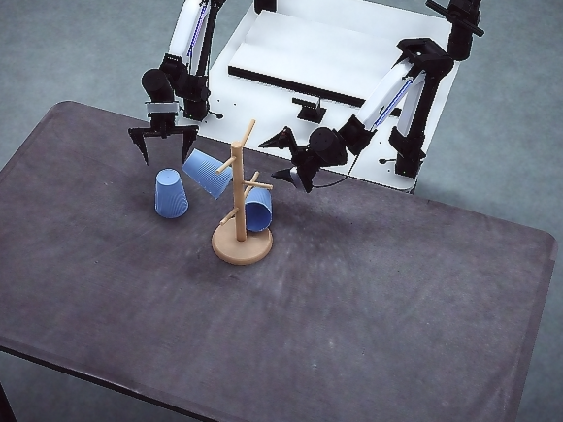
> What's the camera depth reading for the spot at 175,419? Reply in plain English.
Estimated at 2.87 meters.
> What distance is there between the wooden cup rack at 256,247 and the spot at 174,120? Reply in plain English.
Roughly 0.37 meters in a straight line.
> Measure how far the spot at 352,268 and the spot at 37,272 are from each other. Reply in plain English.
Roughly 0.75 meters.
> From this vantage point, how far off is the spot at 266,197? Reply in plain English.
Its depth is about 2.36 meters.
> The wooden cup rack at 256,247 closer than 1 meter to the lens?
No
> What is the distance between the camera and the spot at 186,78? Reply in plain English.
2.44 meters from the camera.
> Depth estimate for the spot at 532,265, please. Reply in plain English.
Somewhere near 2.31 meters.
